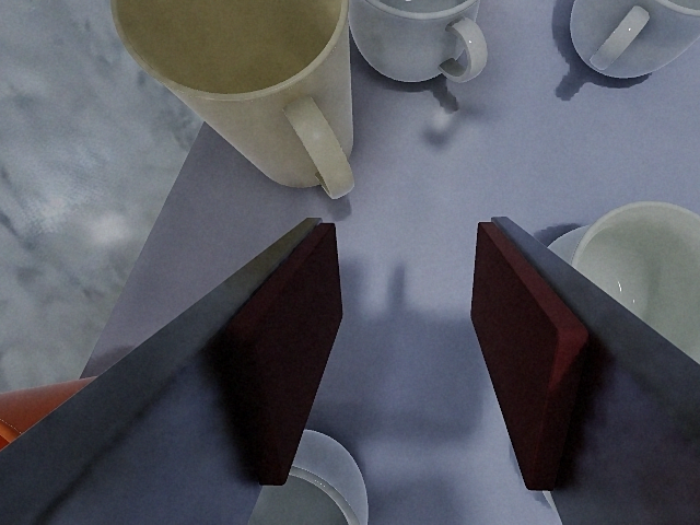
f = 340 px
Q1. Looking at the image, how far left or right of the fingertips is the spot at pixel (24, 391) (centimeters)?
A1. Left: 13.8 cm.

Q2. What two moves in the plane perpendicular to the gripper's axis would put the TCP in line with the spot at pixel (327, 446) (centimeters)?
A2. Left: 3.9 cm and down: 12.0 cm.

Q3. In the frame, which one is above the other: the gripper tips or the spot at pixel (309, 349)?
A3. The gripper tips.

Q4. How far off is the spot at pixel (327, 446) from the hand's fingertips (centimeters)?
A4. Approximately 13.7 cm.

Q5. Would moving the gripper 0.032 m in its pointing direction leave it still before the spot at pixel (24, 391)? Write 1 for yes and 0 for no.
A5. 0

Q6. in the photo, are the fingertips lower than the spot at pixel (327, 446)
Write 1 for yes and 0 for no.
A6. 0.

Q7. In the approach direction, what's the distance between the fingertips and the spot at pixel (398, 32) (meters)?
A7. Approximately 0.143 m.

